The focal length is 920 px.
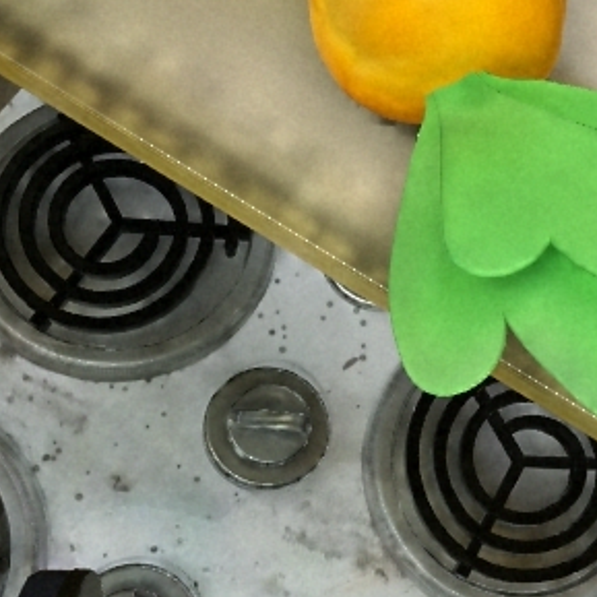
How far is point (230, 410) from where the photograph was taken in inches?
15.42

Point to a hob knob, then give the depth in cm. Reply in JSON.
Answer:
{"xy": [279, 426], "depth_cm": 37.9}

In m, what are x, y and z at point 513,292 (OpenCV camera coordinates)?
(0.028, -0.001, 0.117)

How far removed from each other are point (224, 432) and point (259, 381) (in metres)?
0.026

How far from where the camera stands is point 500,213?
12.1 centimetres

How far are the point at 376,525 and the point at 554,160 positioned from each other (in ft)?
0.935

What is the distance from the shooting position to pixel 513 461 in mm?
391

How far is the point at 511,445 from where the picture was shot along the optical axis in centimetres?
39.0

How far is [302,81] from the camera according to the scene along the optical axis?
0.574 ft

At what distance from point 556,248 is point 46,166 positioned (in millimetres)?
335

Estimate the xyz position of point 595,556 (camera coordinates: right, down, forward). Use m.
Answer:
(0.124, 0.108, 0.371)

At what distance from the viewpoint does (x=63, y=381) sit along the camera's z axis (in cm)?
40.2

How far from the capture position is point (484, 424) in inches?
15.70

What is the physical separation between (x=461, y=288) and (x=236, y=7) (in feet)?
0.278

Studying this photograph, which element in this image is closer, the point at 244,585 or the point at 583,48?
the point at 583,48

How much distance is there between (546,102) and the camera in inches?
5.35
